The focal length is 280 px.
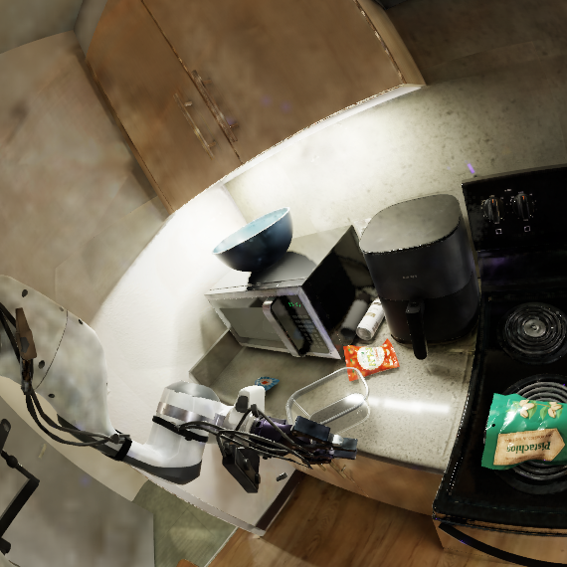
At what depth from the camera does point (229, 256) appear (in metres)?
0.807

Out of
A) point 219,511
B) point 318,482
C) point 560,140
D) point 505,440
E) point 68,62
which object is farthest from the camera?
point 318,482

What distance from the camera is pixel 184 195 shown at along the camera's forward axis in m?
0.826

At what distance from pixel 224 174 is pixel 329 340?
0.511 meters

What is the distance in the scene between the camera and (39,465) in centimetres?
88.5

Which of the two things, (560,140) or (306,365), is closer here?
(560,140)

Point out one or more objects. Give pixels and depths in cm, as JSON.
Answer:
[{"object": "black air fryer", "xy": [436, 294], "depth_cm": 56.1}, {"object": "cabinet door", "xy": [175, 121], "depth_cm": 64.7}, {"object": "white can", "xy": [376, 307], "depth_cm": 82.0}, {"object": "oven door", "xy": [470, 542], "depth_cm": 24.3}, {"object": "green packet", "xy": [539, 420], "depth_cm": 27.1}]

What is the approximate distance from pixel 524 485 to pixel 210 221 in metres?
1.190

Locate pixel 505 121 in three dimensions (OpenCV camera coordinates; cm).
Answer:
(52.4, -39.1, 44.8)

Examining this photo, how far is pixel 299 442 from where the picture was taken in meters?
0.409

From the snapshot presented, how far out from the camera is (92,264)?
2.435 feet

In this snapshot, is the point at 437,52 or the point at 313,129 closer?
the point at 437,52

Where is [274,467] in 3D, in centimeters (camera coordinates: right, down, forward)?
(-5.0, 90.6, 119.7)

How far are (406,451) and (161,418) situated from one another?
17.98 inches

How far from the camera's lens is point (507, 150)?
48.7 centimetres

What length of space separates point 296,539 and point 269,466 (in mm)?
445

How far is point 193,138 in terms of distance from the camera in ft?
2.148

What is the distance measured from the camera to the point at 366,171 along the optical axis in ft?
2.512
